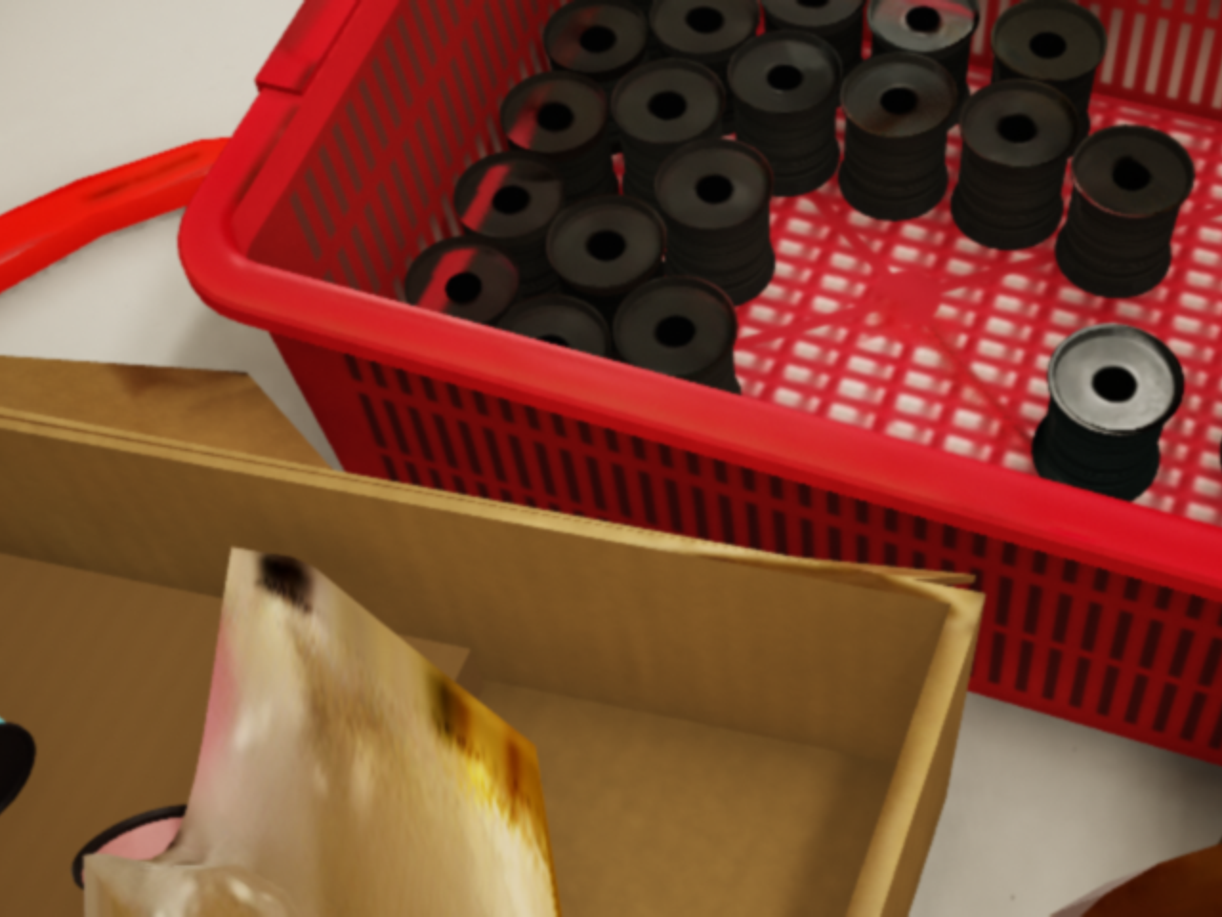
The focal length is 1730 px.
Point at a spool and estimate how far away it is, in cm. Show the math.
Pixel: (797, 106)
Opposite edges: (784, 30), (784, 196)
Span in the image = 196 - 30 = 166 px
True span: about 4.4 cm
Depth = focal length * true span / span in the image = 1730 * 4.4 / 166 = 45.9 cm
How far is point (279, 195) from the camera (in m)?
0.388
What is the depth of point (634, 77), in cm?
46.1
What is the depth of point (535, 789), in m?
0.325
